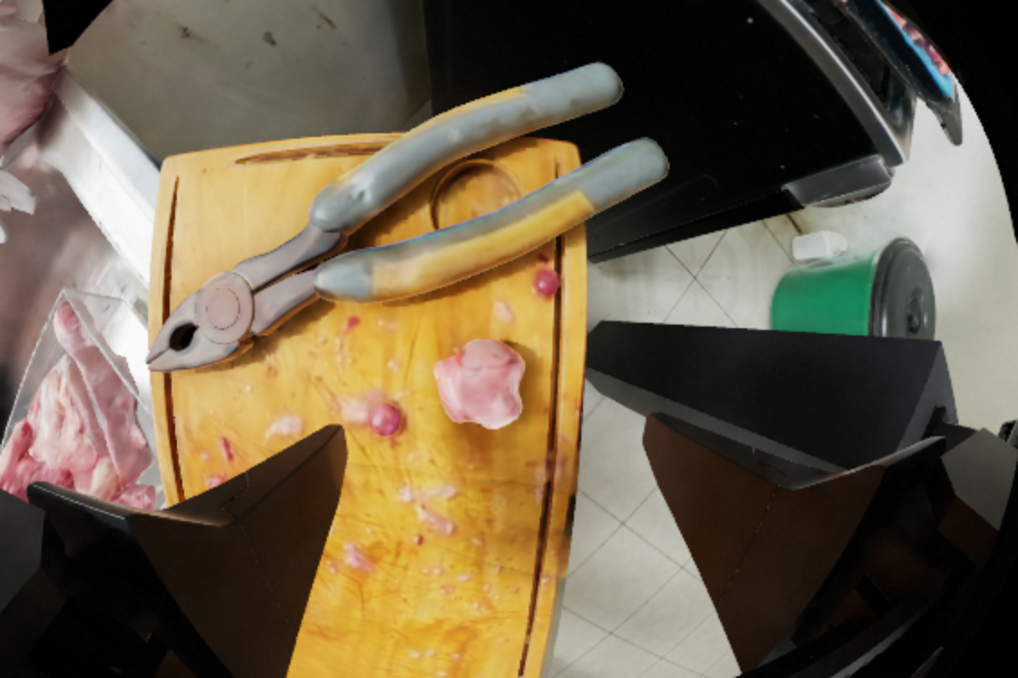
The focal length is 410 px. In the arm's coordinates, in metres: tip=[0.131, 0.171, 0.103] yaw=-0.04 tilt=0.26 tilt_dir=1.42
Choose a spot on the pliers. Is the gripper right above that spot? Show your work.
Pliers: pixel (275, 282)
Going straight down, the gripper lands at: (491, 421)
Error right in the image ≈ -0.073 m
Error up in the image ≈ 0.047 m
Image right, in the arm's axes = (cos(yaw), sin(yaw)) = (cos(-0.04), sin(-0.04)) = (0.999, -0.040)
Image up, in the arm's axes = (-sin(yaw), cos(yaw)) = (0.040, 0.999)
Move = error right * image right + error up * image up = -0.073 * (0.999, -0.040) + 0.047 * (0.040, 0.999) = (-0.071, 0.050) m
Goal = tip + move = (0.131, 0.171) + (-0.071, 0.050) = (0.060, 0.221) m
Length of the move = sqrt((-0.071)^2 + 0.050^2) = 0.087 m
Lined up (within 0.02 m)? 0.087 >= 0.02, so no
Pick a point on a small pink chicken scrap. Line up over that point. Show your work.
Small pink chicken scrap: pixel (490, 370)
Going straight down, the gripper lands at: (491, 421)
Error right in the image ≈ 0.000 m
Error up in the image ≈ 0.017 m
Image right, in the arm's axes = (cos(yaw), sin(yaw)) = (cos(-0.04), sin(-0.04)) = (0.999, -0.040)
Image up, in the arm's axes = (-sin(yaw), cos(yaw)) = (0.040, 0.999)
Move = error right * image right + error up * image up = 0.000 * (0.999, -0.040) + 0.017 * (0.040, 0.999) = (0.001, 0.017) m
Goal = tip + move = (0.131, 0.171) + (0.001, 0.017) = (0.132, 0.188) m
Length of the move = sqrt(0.001^2 + 0.017^2) = 0.017 m
Lined up before the move (within 0.02 m)? 0.017 < 0.02, so yes
